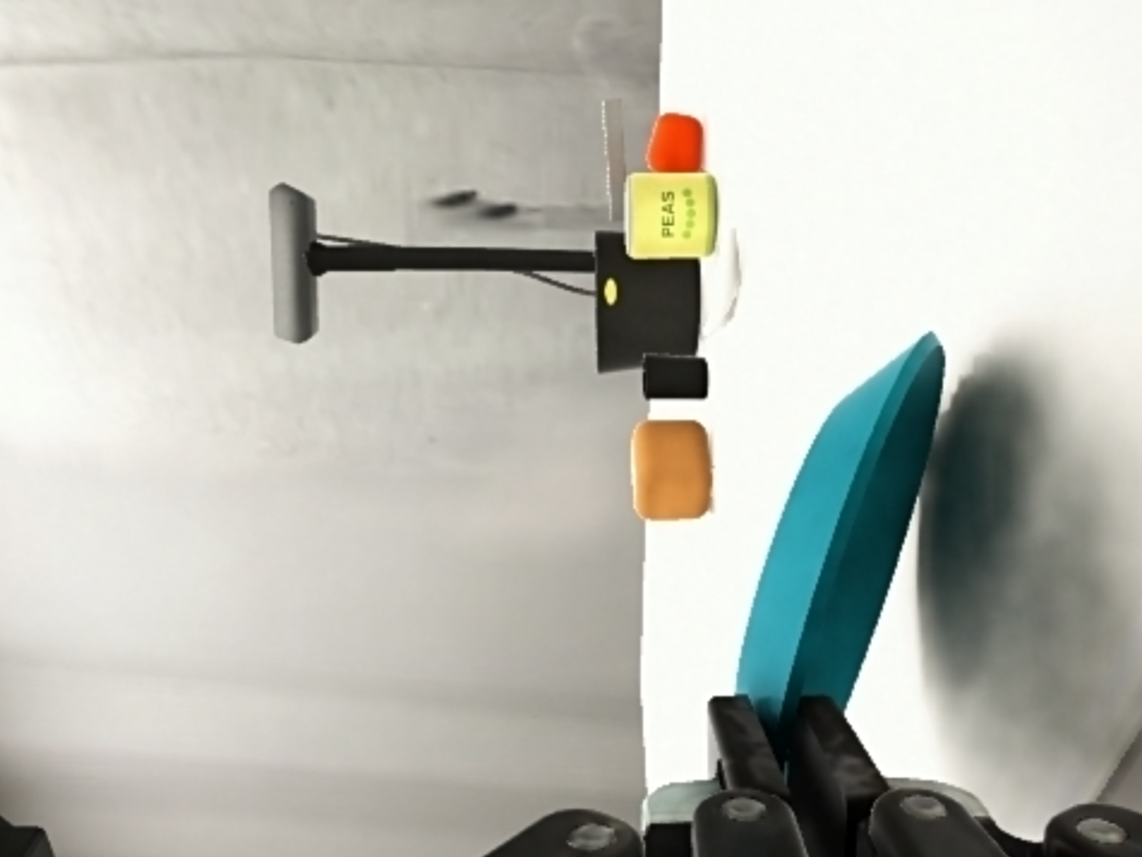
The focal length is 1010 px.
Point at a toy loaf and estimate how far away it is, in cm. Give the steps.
Location: (680, 474)
Edges: (671, 420), (671, 520)
Size in the image = 520 - 420 = 100 px
Real size ≈ 6.3 cm
Distance from the camera = focal length · real size / size in the image = 1010 · 6.3 / 100 = 63.6 cm
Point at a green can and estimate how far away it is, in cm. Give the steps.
Location: (692, 214)
Edges: (626, 216), (717, 216)
Size in the image = 717 - 626 = 91 px
Real size ≈ 5.1 cm
Distance from the camera = focal length · real size / size in the image = 1010 · 5.1 / 91 = 56.6 cm
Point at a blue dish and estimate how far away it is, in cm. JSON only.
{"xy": [860, 490], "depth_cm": 14.9}
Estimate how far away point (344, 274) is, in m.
1.853
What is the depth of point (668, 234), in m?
0.574
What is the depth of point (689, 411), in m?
0.758
